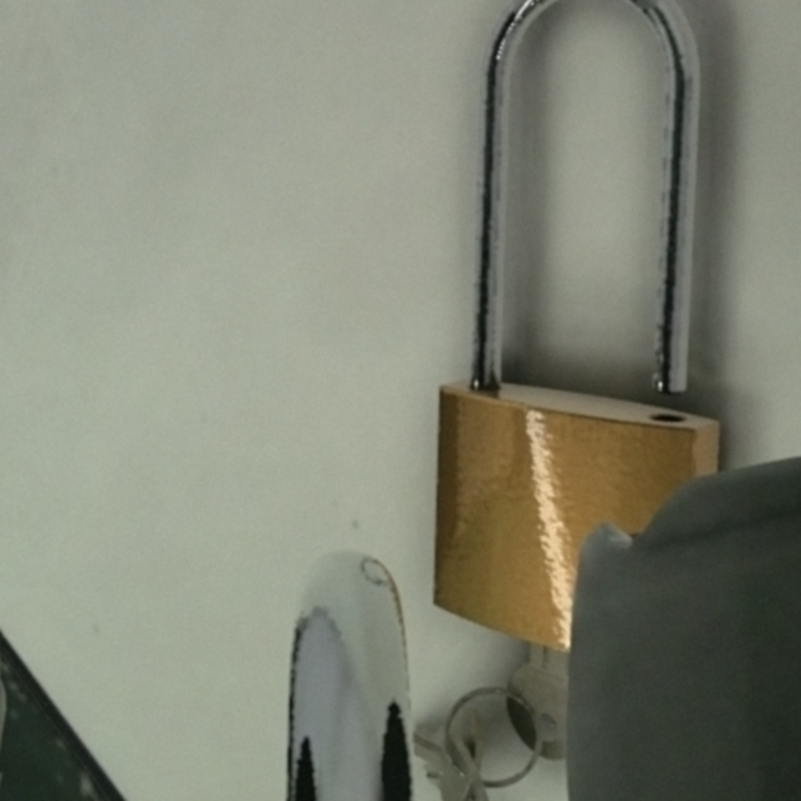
The brass padlock at (492, 535): offset from the fingertips, in the hand frame?
Options: 0.027 m right; 0.119 m down; 0.154 m forward | 0.027 m left; 0.119 m up; 0.154 m forward | 0.027 m right; 0.119 m up; 0.154 m forward | 0.027 m left; 0.119 m down; 0.154 m forward
-> 0.027 m right; 0.119 m down; 0.154 m forward
Would point (115, 284) remain out ahead of the end effector after it moves 0.6 m forward?
Options: Yes | No
-> No
how far sideways is point (115, 284) from the tool tip
Options: 0.059 m left | 0.059 m right
-> 0.059 m left
